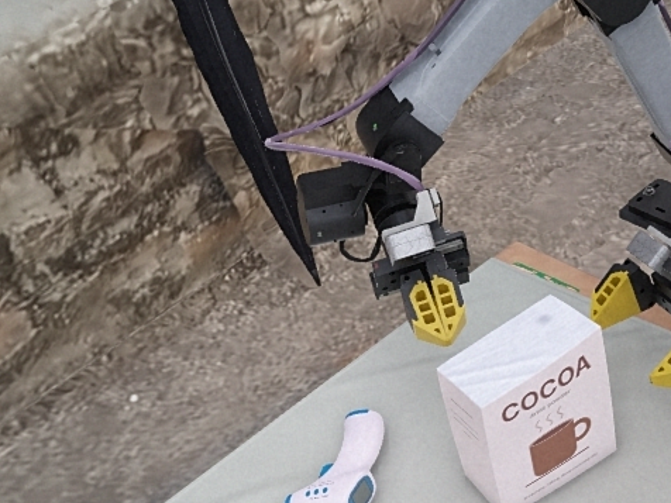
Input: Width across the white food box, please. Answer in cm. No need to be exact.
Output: I'd estimate 17 cm.
